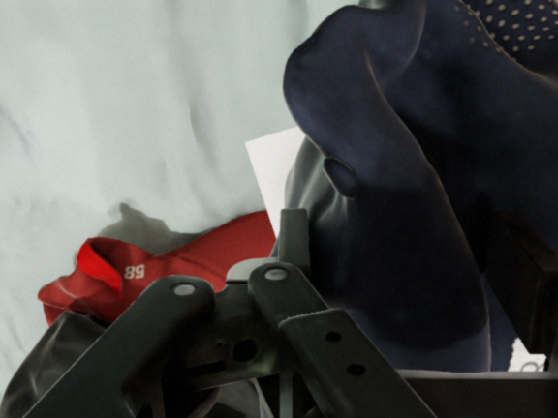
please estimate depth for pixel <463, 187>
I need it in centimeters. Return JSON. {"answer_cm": 17.3}
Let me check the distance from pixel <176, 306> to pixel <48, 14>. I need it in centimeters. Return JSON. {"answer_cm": 31.9}
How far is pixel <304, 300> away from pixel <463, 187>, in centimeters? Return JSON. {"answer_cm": 8.1}
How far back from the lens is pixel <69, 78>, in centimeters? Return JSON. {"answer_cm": 37.7}
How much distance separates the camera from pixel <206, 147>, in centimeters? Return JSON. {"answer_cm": 38.5}
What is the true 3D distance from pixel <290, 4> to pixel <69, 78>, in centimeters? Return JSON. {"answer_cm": 14.9}
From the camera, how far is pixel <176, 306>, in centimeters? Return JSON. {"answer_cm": 11.2}
